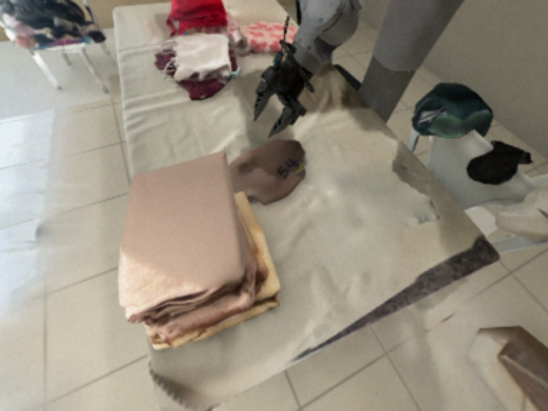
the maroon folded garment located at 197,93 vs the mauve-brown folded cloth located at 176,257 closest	the mauve-brown folded cloth
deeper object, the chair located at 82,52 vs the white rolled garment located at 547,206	the chair
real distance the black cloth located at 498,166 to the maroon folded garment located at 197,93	0.806 m
